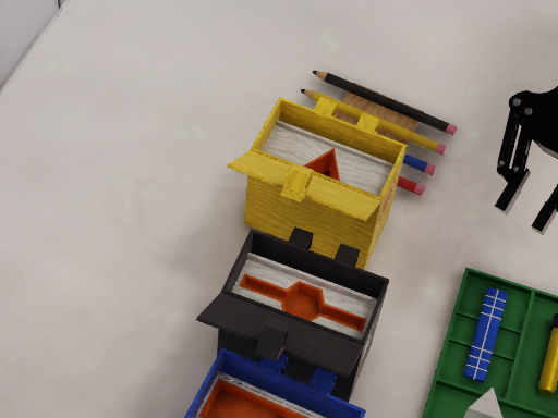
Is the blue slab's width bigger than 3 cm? no
